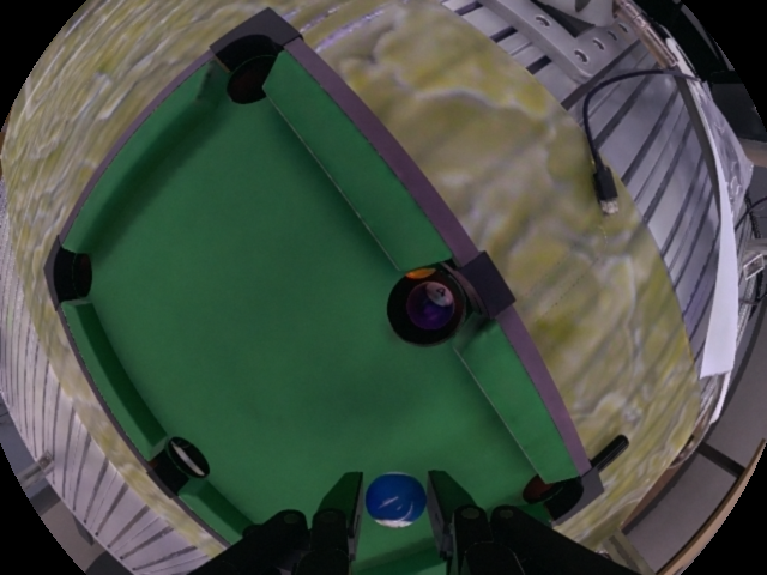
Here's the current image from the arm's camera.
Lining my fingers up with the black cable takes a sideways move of 16.4cm to the right.
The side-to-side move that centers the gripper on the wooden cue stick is 20.6cm to the right.
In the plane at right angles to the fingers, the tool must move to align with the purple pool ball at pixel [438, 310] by 2.1cm to the right and 7.8cm up.
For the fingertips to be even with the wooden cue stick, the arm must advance 7.4cm.
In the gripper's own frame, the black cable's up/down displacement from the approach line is 16.3cm up.
